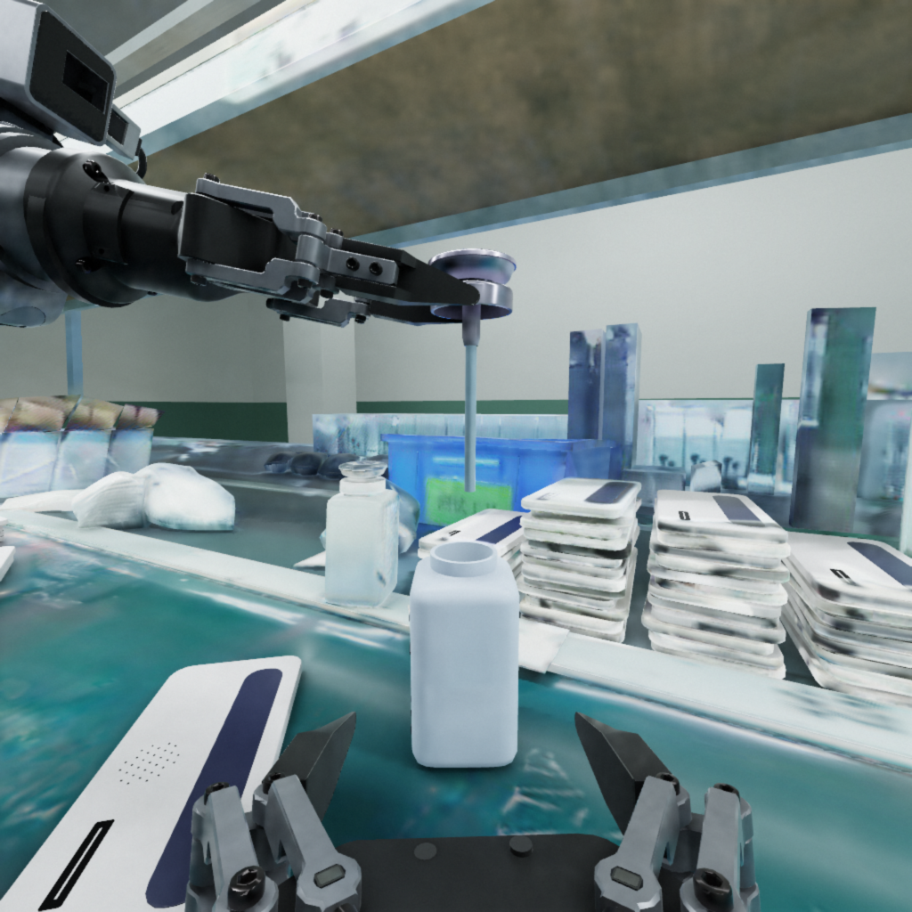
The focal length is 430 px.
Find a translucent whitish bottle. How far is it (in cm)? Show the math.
Location: (375, 572)
Endpoints: (360, 606), (363, 494)
Size in pixels = √((363 - 360)² + (606 - 494)²) = 112 px
Physical size ≈ 9.4 cm
Depth = focal length × physical size / size in pixels = 430 × 9.4 / 112 = 36.1 cm
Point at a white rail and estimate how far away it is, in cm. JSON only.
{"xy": [623, 670], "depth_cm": 27.6}
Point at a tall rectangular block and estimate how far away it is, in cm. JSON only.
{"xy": [830, 410], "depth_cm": 66.3}
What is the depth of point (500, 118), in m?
0.519
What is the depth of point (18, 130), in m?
0.202
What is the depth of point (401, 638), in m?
0.331
